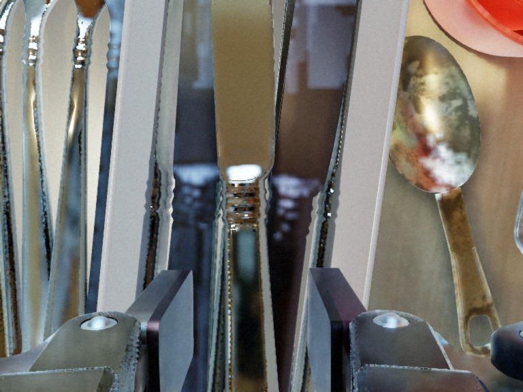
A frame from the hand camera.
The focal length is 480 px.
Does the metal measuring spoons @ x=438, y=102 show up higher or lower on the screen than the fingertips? Higher.
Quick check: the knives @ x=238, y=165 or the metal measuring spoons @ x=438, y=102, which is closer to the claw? The knives.
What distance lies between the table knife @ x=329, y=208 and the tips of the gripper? About 2.2 inches.
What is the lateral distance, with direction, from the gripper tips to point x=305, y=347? Right: 0.7 inches.
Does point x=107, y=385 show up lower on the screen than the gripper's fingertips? Yes.
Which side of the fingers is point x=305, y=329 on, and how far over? Right: 0.7 inches.
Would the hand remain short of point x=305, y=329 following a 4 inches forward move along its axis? No.
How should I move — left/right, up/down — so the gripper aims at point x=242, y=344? Left: 0.1 inches / down: 0.9 inches.
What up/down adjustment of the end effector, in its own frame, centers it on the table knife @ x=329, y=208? Up: 0.7 inches.
